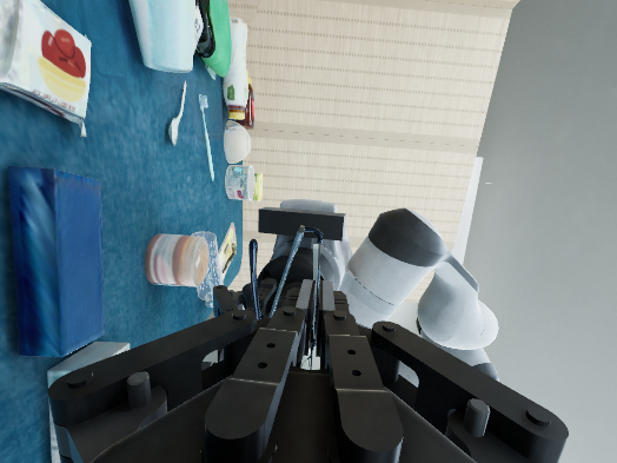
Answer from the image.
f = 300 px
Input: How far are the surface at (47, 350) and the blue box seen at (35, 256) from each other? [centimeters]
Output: 7.9 cm
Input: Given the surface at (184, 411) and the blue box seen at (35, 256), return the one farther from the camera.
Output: The blue box seen at (35, 256)
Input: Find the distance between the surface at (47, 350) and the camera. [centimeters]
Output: 25.1 cm
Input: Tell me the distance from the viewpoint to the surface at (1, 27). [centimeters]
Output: 21.7 cm
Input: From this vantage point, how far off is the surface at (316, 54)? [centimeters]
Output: 124.5 cm
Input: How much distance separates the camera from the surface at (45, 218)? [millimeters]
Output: 244 mm
